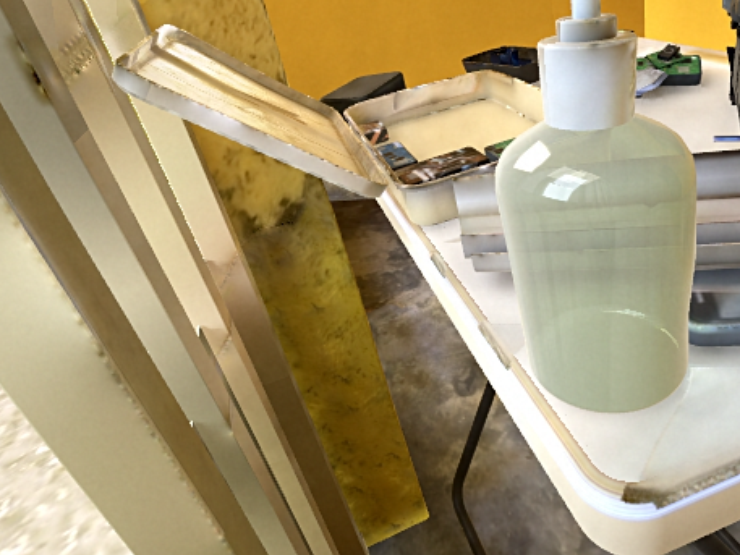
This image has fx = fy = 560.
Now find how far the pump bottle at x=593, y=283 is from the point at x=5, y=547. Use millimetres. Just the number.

1906

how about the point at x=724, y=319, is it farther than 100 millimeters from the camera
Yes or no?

Yes

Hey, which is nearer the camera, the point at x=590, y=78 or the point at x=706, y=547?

point at x=590, y=78

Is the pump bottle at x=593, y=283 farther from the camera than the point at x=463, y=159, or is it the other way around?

point at x=463, y=159

